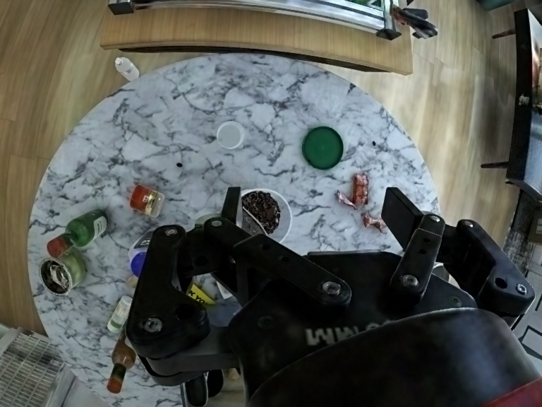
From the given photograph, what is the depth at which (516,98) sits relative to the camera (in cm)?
121.4

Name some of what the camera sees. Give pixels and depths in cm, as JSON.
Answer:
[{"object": "white bottle", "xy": [130, 71], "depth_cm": 95.0}, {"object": "open can", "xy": [58, 284], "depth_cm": 44.1}, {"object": "green sauce bottle", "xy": [85, 231], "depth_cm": 37.3}, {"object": "clear measuring scoop", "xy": [232, 132], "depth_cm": 49.3}, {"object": "green lid", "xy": [322, 138], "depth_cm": 52.8}, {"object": "small jar", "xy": [151, 205], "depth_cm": 44.4}]

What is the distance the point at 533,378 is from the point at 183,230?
11.7 centimetres

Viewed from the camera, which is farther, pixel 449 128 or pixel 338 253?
pixel 449 128

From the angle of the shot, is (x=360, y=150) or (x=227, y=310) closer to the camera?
(x=227, y=310)

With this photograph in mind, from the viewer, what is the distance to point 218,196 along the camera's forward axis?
510 millimetres

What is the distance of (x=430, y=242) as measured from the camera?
9.3cm

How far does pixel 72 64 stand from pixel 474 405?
5.030ft

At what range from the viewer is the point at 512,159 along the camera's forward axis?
1.246 m

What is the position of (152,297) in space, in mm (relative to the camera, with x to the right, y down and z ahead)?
(-35, 28, 75)

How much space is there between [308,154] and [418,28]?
0.354 meters

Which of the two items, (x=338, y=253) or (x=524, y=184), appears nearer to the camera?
(x=338, y=253)

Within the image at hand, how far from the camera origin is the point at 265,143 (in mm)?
510

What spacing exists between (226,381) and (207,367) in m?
0.652

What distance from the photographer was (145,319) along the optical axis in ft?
0.220

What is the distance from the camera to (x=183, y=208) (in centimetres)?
50.0

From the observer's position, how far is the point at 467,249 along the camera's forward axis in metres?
0.115

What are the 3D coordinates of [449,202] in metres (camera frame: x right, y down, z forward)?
(1.152, -0.007, 1.554)
